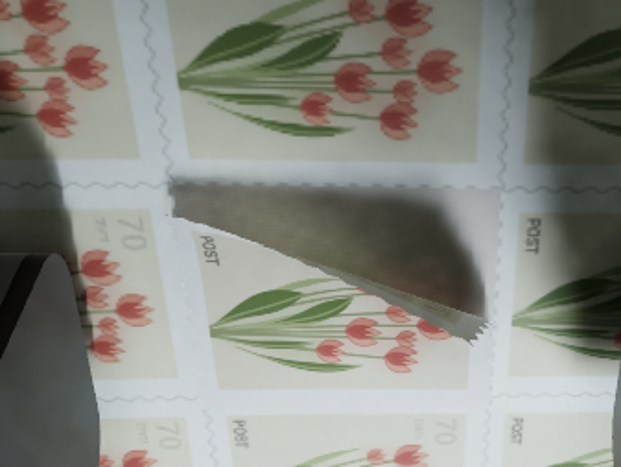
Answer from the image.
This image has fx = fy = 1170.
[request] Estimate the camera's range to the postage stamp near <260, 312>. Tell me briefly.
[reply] Looking through the camera, the postage stamp near <260, 312> is about 9.6 cm away.
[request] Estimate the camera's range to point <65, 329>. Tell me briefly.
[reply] Looking through the camera, point <65, 329> is about 8.7 cm away.
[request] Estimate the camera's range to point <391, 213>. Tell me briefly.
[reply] Looking through the camera, point <391, 213> is about 9.1 cm away.
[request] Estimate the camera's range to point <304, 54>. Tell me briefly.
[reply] Looking through the camera, point <304, 54> is about 8.3 cm away.
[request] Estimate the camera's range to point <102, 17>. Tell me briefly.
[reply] Looking through the camera, point <102, 17> is about 8.3 cm away.
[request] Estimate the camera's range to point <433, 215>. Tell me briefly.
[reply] Looking through the camera, point <433, 215> is about 9.0 cm away.
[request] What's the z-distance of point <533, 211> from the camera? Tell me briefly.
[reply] Along the camera's viewing axis, point <533, 211> is 8.9 cm out.
